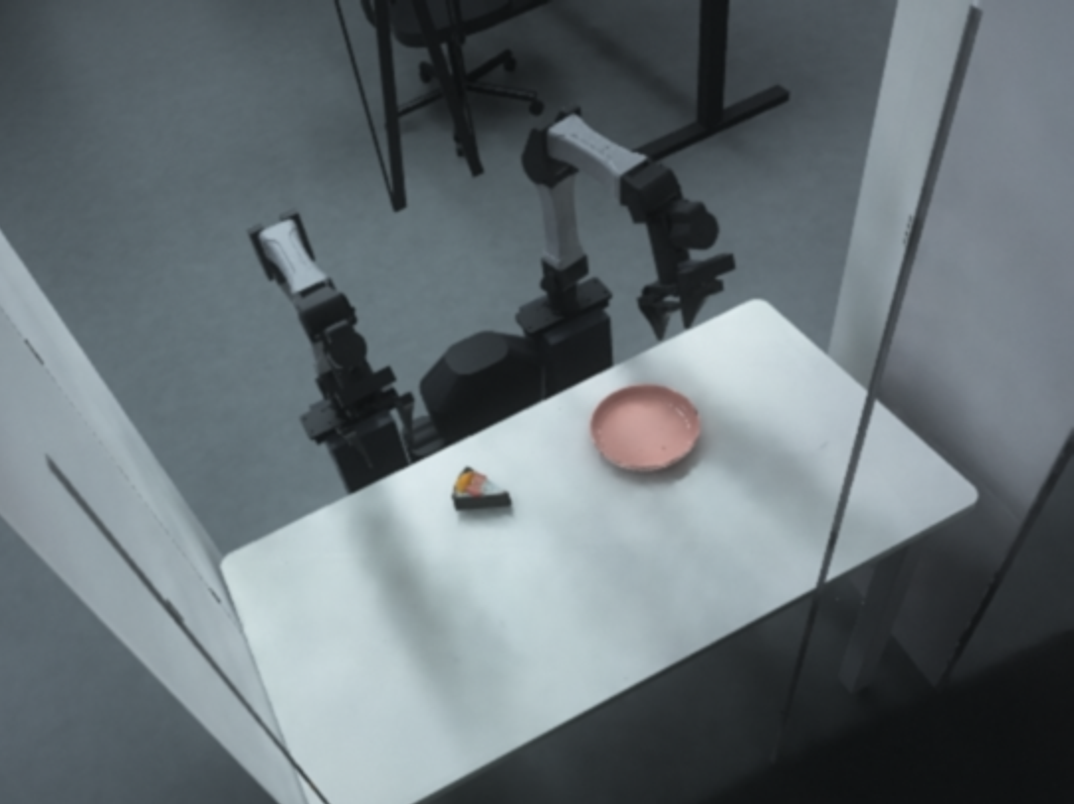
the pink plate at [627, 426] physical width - 0.2 m.
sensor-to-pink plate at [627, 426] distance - 1.8 m.
